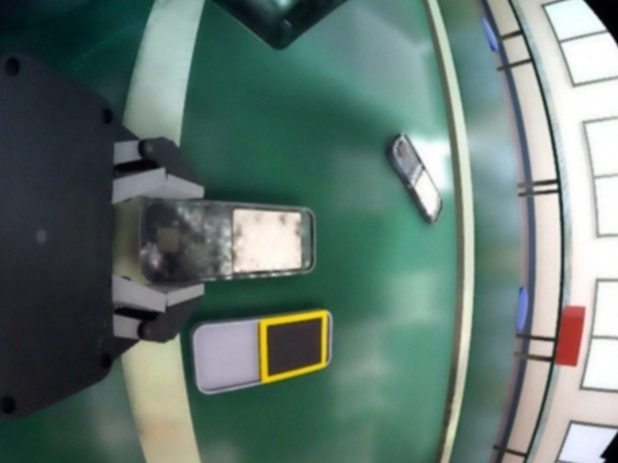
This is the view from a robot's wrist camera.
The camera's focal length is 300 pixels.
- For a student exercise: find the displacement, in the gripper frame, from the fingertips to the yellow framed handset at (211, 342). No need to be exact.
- right 0 cm, down 7 cm and forward 2 cm
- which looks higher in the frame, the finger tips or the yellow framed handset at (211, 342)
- the finger tips
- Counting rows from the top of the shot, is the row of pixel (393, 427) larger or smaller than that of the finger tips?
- larger
